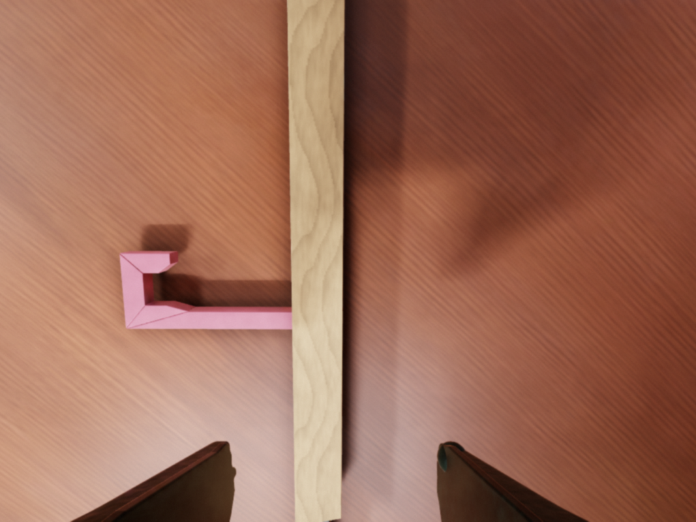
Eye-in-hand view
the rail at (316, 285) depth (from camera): 10.9 cm
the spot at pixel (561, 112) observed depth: 11.8 cm
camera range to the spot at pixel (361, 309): 12.6 cm
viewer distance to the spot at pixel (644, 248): 12.5 cm
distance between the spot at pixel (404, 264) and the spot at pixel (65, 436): 14.2 cm
